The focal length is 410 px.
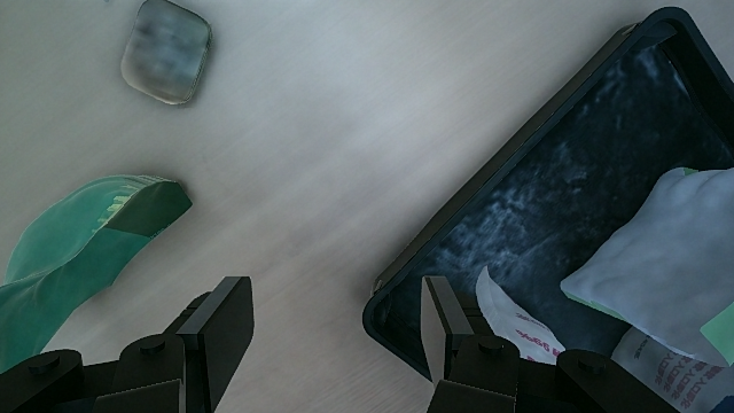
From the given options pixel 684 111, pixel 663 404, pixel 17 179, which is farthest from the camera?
pixel 684 111

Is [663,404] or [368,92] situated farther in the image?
[368,92]

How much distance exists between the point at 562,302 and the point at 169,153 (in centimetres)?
30.5

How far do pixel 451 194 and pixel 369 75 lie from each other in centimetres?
9.9

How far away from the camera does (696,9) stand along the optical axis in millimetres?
278

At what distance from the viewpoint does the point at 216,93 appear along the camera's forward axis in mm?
253

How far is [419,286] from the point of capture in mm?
300

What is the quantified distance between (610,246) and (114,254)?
13.27 inches

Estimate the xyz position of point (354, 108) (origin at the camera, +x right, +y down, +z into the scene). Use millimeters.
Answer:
(-8, -63, 266)

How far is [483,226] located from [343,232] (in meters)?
0.100

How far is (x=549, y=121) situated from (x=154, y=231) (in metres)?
0.259

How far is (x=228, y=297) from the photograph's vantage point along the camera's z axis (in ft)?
0.369

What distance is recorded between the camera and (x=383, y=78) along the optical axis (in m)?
0.264

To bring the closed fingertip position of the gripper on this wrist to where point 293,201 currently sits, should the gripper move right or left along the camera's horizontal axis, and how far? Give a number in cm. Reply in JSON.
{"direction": "left", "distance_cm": 4.0}

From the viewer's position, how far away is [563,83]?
11.02 inches

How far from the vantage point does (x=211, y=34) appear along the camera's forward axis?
23.9 cm

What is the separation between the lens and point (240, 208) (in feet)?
0.899

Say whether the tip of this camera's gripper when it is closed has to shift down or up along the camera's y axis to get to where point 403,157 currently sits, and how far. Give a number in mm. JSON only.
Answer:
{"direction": "up", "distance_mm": 65}

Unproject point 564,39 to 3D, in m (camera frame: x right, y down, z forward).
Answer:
(0.130, -0.110, 0.272)

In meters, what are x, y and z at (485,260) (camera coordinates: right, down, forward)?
(0.087, 0.040, 0.303)

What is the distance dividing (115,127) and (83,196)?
0.066 metres

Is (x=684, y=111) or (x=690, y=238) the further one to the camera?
(x=684, y=111)

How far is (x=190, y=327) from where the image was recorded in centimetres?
9.7

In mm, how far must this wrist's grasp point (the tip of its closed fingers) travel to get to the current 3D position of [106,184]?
149

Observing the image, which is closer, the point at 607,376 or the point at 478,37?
the point at 607,376

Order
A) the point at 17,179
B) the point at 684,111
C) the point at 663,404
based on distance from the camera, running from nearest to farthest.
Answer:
the point at 663,404 → the point at 17,179 → the point at 684,111

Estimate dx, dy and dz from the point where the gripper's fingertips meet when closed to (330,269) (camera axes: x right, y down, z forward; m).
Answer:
(-0.016, 0.013, 0.164)
